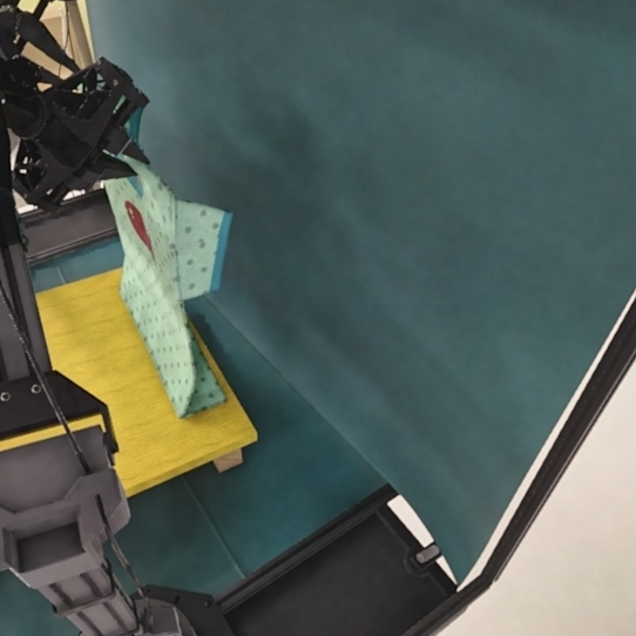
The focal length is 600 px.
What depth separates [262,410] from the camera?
102.8 cm

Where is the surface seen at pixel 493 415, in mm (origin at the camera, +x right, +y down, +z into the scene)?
(196, 110, 670)

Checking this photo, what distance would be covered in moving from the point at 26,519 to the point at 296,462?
614 mm

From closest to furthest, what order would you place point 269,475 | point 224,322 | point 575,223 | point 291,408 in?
1. point 575,223
2. point 269,475
3. point 291,408
4. point 224,322

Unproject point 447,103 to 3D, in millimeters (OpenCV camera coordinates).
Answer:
(126, -208, 593)

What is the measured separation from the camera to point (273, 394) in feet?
3.452

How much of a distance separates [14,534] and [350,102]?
1.837 feet

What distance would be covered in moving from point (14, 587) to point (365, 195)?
70.4 cm

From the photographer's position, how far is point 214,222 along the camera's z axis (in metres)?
0.693

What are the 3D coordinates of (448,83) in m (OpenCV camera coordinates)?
(0.125, -0.223, 0.582)

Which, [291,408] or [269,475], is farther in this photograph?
[291,408]

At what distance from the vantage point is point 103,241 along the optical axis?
1.342 m

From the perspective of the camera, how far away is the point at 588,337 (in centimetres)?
51.2

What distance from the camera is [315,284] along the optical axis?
916 mm

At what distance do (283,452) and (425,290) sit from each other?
400 mm

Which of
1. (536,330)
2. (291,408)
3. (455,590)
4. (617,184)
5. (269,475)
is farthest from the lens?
(291,408)

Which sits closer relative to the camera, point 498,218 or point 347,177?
point 498,218

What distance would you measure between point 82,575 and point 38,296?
2.539 feet

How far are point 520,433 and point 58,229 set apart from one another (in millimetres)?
1152

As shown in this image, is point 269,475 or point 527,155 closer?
point 527,155

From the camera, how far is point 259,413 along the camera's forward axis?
1.022 meters

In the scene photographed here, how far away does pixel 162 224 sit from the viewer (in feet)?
2.242

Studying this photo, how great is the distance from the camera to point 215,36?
874 mm
